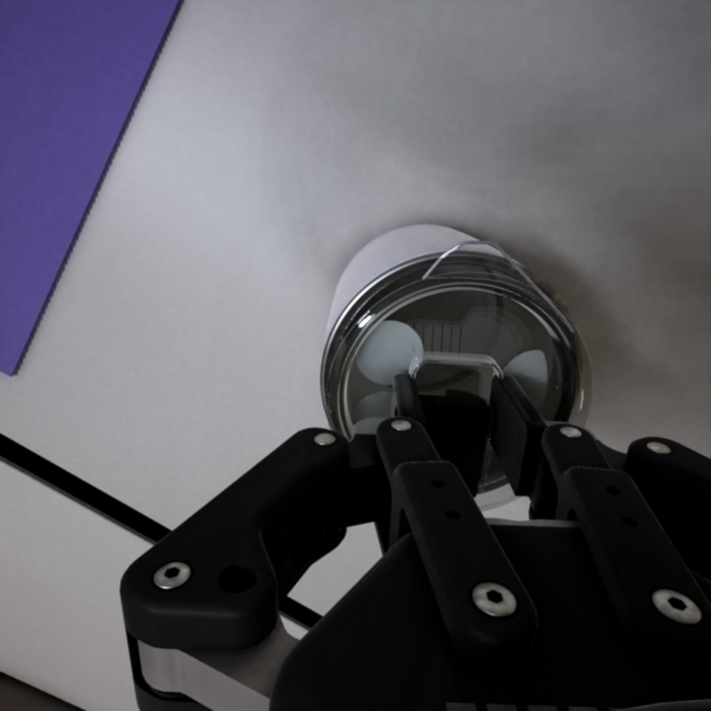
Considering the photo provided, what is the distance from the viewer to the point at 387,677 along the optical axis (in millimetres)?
67

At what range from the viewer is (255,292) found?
0.851 feet

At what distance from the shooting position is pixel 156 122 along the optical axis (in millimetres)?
233

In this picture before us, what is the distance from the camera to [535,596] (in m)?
0.08

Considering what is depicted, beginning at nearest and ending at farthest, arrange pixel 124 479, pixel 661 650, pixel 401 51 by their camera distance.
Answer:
pixel 661 650, pixel 401 51, pixel 124 479

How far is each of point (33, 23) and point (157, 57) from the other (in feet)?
0.17

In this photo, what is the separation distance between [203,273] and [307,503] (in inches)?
6.61

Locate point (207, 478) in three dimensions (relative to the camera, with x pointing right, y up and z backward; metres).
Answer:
(-0.084, -0.070, -0.297)

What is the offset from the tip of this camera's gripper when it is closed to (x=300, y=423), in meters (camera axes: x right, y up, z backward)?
(-0.061, -0.023, -0.113)

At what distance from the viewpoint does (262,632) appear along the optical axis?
0.08 m

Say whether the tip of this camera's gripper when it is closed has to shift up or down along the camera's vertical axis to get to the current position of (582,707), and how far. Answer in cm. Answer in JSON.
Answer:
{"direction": "down", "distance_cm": 2.8}

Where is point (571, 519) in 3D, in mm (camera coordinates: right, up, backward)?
(43, -33, -103)

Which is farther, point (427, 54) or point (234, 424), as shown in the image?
point (234, 424)

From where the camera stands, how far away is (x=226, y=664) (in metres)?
0.07

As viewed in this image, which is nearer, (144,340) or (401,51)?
(401,51)

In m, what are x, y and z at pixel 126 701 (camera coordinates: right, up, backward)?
(-0.158, -0.239, -0.359)

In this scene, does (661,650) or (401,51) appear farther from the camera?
(401,51)

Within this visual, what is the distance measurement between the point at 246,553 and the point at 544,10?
24.2 centimetres

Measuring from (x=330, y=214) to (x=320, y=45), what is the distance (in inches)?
2.77

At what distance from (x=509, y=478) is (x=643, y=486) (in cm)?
3.8

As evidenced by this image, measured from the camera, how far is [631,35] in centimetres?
22.1

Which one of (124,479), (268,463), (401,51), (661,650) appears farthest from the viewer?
(124,479)

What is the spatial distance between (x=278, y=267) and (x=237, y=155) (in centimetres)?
5.4

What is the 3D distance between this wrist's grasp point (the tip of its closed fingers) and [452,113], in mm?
137

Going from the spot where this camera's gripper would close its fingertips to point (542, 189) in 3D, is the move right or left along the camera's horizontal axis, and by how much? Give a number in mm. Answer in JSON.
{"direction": "right", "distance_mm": 56}

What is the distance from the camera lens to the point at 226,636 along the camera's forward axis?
0.247 ft

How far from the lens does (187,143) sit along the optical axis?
0.24 metres
